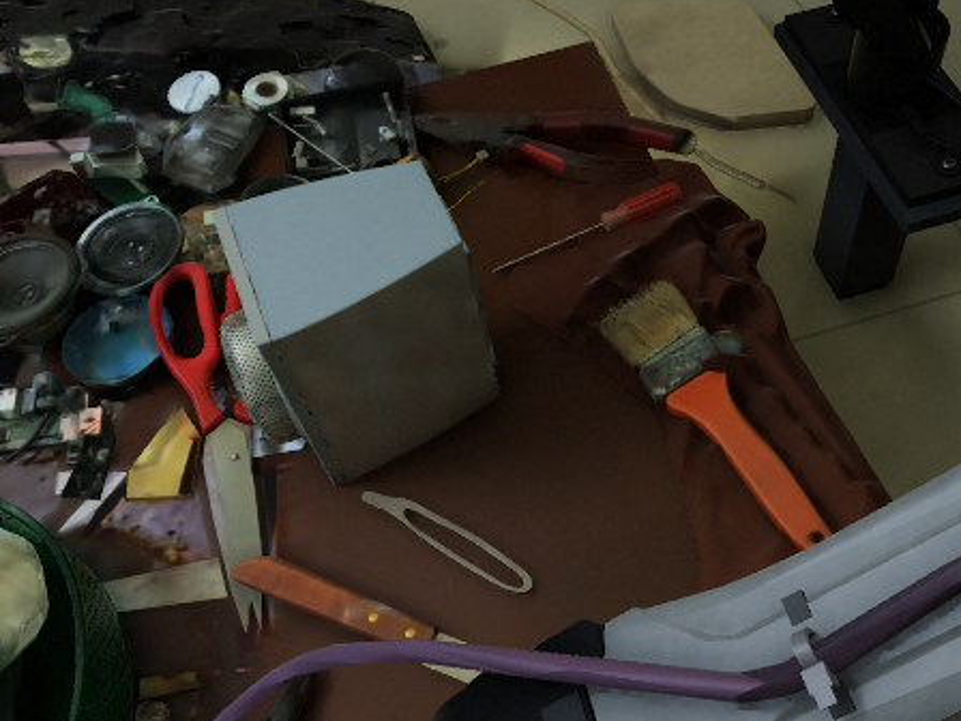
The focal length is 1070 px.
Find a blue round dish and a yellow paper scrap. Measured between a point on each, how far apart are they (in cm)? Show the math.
Blue round dish: at (104, 329), depth ≈ 71.8 cm
Yellow paper scrap: at (172, 464), depth ≈ 66.4 cm
Offset across the image ≈ 10.5 cm
Depth offset = 71.8 − 66.4 = 5.4 cm
Distance = √(offset across the image² + depth offset²) = √(10.5² + 5.4²) = 11.8 cm
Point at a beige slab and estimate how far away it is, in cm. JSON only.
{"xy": [734, 74], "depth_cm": 110.6}
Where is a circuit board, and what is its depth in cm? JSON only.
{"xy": [31, 417], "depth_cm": 68.1}
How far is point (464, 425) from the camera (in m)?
0.671
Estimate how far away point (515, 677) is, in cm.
27.7
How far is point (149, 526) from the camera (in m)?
0.643
